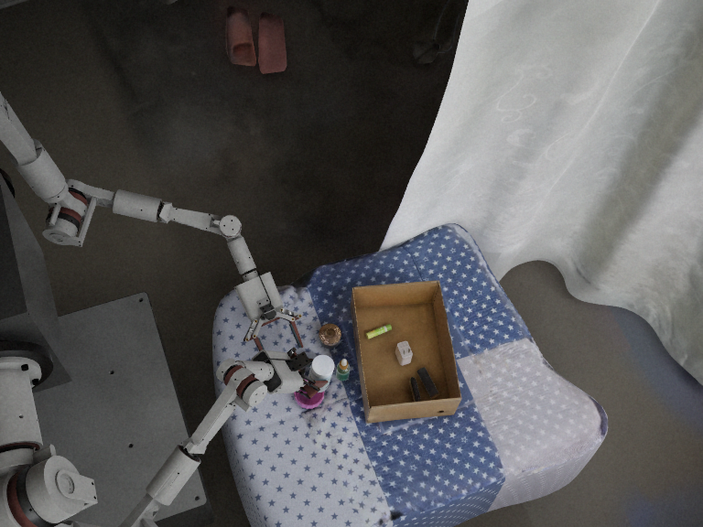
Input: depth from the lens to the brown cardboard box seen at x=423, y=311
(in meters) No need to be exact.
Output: about 2.0 metres
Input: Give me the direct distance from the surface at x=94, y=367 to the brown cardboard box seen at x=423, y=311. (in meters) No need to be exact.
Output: about 0.8 metres
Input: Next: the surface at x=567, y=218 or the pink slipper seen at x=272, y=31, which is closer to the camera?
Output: the surface at x=567, y=218
